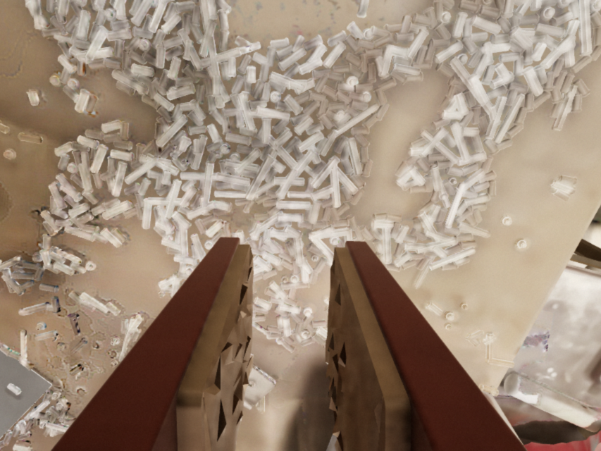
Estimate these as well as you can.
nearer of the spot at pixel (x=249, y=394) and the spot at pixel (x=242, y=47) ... The spot at pixel (x=242, y=47).
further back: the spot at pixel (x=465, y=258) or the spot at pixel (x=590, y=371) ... The spot at pixel (x=590, y=371).
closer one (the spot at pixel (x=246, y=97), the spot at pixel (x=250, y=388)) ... The spot at pixel (x=246, y=97).
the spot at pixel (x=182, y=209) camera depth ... 16 cm.
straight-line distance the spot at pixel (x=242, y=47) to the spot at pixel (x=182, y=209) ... 7 cm.
